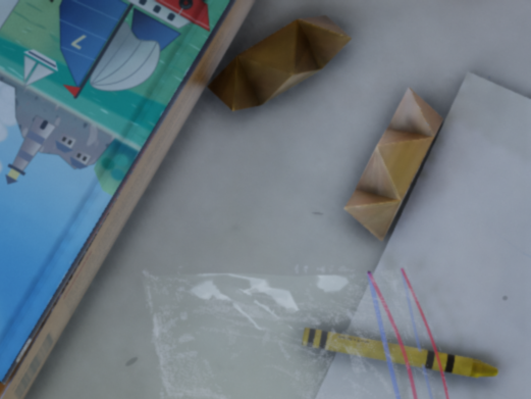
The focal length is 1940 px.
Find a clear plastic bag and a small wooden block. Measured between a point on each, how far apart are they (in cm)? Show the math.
Clear plastic bag: pixel (259, 389), depth ≈ 79.2 cm
Small wooden block: pixel (397, 171), depth ≈ 85.1 cm
Difference in the image plane ≈ 11.3 cm
Depth difference = 85.1 − 79.2 = 5.9 cm
Total distance = √(difference in the image plane² + depth difference²) = √(11.3² + 5.9²) = 12.7 cm
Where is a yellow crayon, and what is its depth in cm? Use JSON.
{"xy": [450, 360], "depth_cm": 84.5}
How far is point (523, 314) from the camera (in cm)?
85.6
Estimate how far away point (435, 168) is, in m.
0.870
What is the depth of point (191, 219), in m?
0.871
